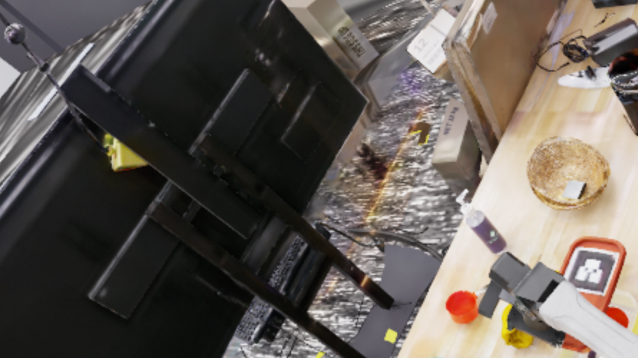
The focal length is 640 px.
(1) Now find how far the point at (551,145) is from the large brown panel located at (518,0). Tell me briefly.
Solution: Estimated: 0.44 m.
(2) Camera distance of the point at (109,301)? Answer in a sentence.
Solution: The camera is 1.90 m from the point at (109,301).
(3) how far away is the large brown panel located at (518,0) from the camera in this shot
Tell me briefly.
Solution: Looks like 1.70 m.
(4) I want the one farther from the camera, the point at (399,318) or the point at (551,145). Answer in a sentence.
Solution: The point at (399,318) is farther.
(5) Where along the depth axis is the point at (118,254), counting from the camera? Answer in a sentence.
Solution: The camera is 1.92 m from the point at (118,254).
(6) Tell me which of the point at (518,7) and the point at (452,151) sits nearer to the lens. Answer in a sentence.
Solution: It's the point at (518,7).
